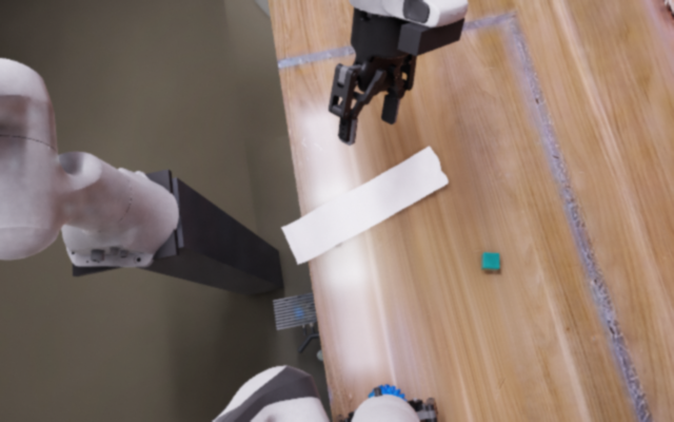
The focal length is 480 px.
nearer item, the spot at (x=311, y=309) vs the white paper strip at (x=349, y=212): the white paper strip at (x=349, y=212)
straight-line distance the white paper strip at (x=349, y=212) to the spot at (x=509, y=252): 288 millimeters
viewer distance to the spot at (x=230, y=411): 438 millimeters
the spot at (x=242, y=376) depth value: 1667 millimeters
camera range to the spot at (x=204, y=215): 1043 millimeters
